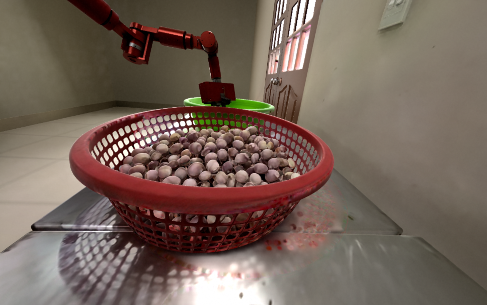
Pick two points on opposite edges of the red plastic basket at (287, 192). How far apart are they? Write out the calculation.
True size ≈ 23.9 cm
Edges: (77, 179), (328, 179)
Apparent size = 328 - 77 = 251 px
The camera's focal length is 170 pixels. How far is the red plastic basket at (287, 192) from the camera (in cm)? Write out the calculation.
Depth = focal length * true size / apparent size = 170 * 23.9 / 251 = 16.2 cm
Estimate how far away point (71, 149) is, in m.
0.184
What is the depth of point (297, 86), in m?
1.029
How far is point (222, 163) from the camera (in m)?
0.332
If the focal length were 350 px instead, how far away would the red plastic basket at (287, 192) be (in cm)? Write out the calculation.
Depth = focal length * true size / apparent size = 350 * 23.9 / 251 = 33.3 cm
